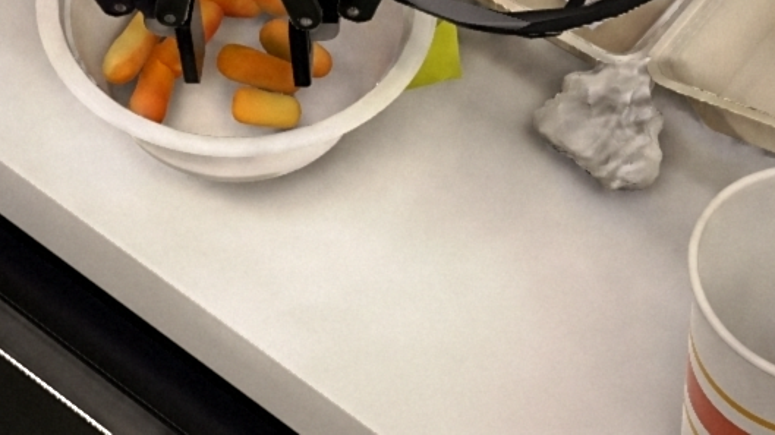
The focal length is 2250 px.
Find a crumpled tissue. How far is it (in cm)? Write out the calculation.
Position in the image: (611, 116)
Edge pixels: (540, 135), (663, 120)
Size in the image = √((663 − 540)² + (135 − 120)²) = 124 px
Real size ≈ 4.9 cm
Distance from the camera = focal length × real size / size in the image = 2250 × 4.9 / 124 = 88.9 cm
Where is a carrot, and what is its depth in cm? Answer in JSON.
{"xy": [116, 66], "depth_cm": 89.3}
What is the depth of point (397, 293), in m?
0.855
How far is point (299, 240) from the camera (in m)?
0.870
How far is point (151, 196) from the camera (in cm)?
88.3
